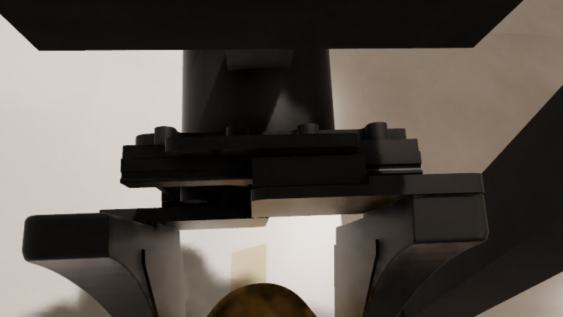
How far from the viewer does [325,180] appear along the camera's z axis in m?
0.105

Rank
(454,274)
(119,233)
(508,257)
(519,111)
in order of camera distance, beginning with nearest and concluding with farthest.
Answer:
(119,233), (508,257), (454,274), (519,111)

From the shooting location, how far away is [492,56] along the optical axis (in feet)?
5.212

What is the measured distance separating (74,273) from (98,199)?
0.689ft

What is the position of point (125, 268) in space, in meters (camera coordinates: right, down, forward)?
(-0.041, 0.029, 0.111)

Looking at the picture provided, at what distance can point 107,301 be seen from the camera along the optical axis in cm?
12.8

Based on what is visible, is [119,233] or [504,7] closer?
[504,7]

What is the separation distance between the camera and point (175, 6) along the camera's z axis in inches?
2.78

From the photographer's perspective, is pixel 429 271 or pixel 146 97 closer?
pixel 429 271

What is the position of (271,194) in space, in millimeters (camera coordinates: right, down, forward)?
(-2, 9, 102)

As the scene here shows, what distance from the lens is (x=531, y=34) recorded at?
1.685 metres

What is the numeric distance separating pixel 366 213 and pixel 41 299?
229mm

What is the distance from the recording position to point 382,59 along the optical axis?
5.027 feet

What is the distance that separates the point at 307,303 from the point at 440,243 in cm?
18.9

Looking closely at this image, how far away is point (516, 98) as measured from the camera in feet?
4.839

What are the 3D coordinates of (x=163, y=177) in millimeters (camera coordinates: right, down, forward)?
(-31, 5, 108)

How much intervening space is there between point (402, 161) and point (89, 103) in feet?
1.034

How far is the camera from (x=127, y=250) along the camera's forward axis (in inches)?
4.44

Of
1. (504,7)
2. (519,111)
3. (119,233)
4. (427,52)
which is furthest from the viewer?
(427,52)

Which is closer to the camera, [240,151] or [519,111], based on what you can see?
[240,151]

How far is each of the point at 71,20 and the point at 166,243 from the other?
0.108 metres

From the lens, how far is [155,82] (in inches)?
14.71

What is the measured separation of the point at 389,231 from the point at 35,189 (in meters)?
0.282
